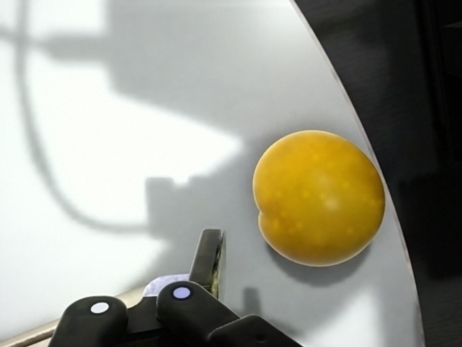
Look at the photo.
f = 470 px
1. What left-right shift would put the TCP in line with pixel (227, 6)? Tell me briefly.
Just about 46 millimetres left.
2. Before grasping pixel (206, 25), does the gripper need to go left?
yes
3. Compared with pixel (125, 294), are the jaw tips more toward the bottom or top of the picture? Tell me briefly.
The jaw tips are closer to the top edge than pixel (125, 294).
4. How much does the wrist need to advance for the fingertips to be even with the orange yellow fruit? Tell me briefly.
18 millimetres along the approach axis.
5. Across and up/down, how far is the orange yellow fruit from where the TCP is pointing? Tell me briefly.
Roughly 4 millimetres left and 1 millimetre up.
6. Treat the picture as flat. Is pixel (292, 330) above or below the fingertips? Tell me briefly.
In the picture, pixel (292, 330) is below the fingertips.
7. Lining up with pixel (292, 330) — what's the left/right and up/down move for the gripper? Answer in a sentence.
Translate 11 millimetres left and 95 millimetres down.
